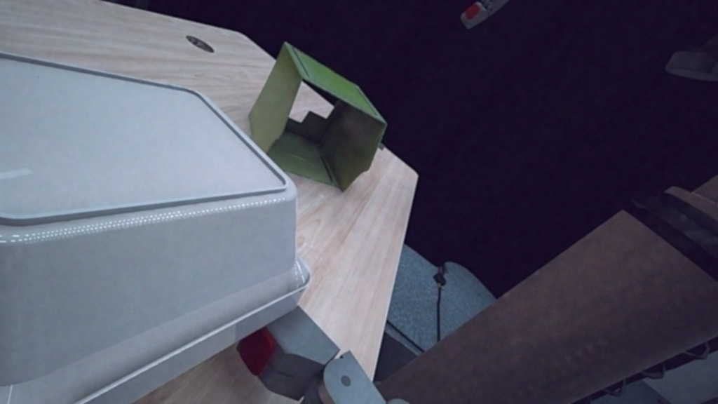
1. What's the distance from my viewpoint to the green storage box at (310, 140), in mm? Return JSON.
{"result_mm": 551}
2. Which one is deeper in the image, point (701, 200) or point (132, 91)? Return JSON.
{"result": "point (701, 200)"}
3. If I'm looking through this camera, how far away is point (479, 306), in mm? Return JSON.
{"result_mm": 1859}
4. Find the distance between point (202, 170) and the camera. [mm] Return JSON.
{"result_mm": 143}
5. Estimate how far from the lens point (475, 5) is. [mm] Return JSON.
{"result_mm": 696}
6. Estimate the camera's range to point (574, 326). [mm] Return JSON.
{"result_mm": 369}
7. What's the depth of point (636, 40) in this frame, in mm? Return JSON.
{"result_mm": 1268}
